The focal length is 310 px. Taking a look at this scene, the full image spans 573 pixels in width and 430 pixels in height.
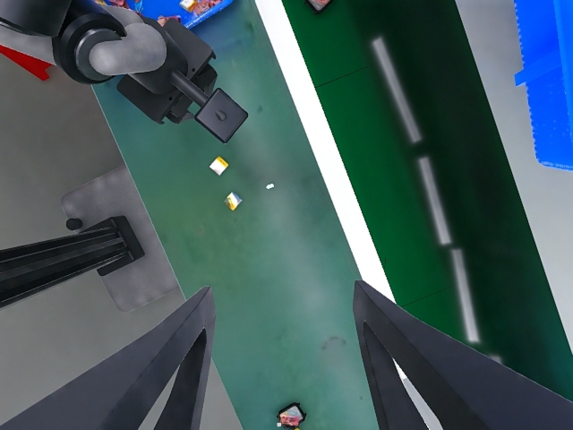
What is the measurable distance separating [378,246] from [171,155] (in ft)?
1.27

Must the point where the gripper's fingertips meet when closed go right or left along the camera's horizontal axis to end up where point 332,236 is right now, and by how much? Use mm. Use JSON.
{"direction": "right", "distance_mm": 81}

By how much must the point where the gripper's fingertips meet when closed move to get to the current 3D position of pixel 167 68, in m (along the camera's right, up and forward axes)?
(-0.116, 0.175, 0.190)

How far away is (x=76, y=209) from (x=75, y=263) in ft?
1.27

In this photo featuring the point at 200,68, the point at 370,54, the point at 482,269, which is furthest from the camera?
the point at 482,269

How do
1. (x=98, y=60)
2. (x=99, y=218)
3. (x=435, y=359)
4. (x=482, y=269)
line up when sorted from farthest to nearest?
(x=99, y=218)
(x=482, y=269)
(x=98, y=60)
(x=435, y=359)

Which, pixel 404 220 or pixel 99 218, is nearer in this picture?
pixel 404 220

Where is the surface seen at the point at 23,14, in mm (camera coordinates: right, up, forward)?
(-155, 118, 182)

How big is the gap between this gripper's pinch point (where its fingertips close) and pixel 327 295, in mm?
448

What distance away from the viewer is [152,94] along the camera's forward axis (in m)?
0.34

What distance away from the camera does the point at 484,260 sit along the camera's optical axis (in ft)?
1.81

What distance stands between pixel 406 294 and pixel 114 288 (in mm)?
977

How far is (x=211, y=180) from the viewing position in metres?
0.52

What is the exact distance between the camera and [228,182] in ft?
1.72

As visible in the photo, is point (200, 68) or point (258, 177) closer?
point (200, 68)

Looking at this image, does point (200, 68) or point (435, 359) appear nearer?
point (435, 359)

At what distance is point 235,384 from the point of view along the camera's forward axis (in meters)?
0.55

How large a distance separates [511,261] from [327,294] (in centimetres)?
33.5

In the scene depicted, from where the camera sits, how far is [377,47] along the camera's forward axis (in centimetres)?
51.7

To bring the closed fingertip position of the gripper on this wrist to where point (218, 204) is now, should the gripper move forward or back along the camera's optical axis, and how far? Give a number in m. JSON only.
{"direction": "forward", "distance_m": 0.410}

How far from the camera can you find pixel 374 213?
538 mm

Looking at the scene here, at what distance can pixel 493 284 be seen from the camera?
55.5 centimetres

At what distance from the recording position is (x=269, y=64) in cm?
51.2

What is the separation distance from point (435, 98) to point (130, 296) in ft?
3.56

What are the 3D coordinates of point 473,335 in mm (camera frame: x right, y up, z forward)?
(338, -218, 561)

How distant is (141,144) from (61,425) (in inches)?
20.93

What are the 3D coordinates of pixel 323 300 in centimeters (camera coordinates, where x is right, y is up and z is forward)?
(6.5, -15.1, 54.5)
